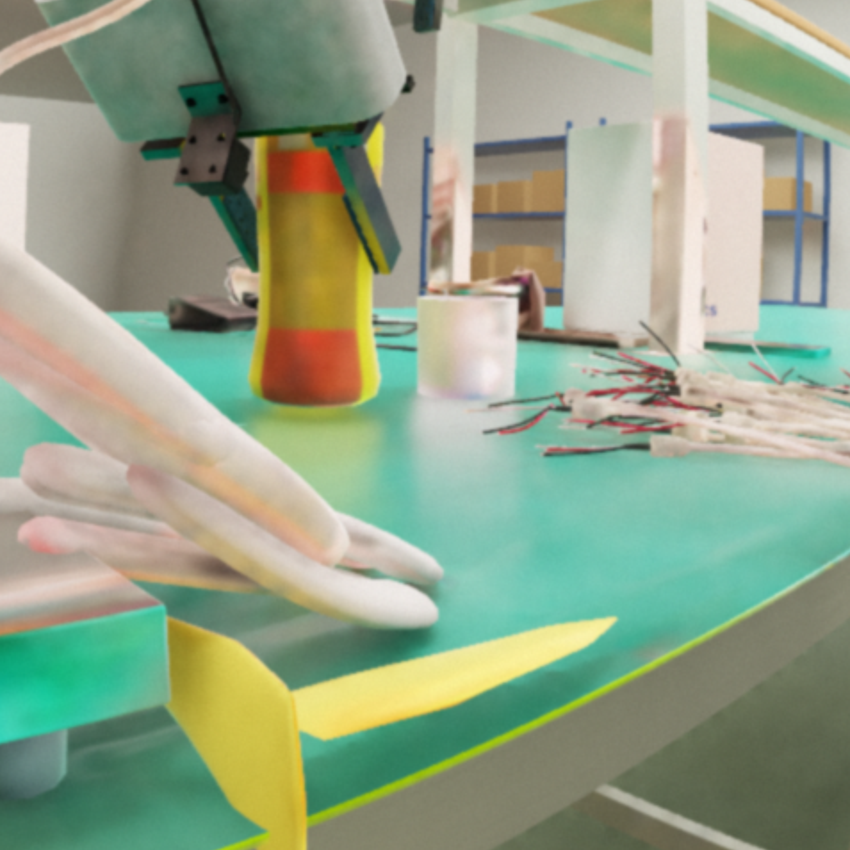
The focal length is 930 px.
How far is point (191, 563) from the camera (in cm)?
16.5
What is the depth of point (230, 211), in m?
0.48
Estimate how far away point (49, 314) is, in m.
0.12
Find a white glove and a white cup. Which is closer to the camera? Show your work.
White glove: at (243, 524), depth: about 15.6 cm
White cup: at (453, 325), depth: about 55.8 cm
Depths: 15.6 < 55.8
Answer: white glove
